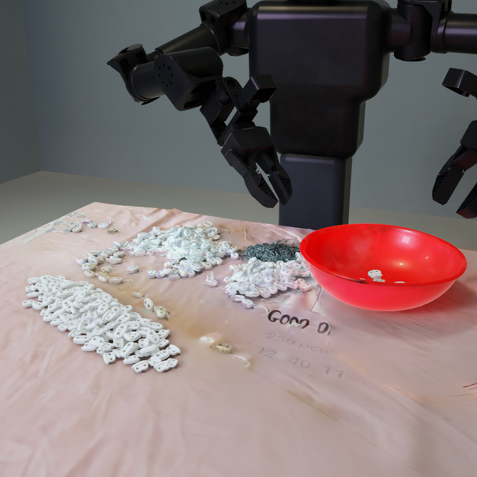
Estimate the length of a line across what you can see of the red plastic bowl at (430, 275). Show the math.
True span ≈ 22.7 cm
Opposite edges: (305, 262), (463, 273)
Span in the image = √((463 - 305)² + (273 - 262)²) = 158 px
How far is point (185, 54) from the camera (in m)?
1.02
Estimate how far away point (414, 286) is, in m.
0.74
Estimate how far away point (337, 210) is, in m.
1.42
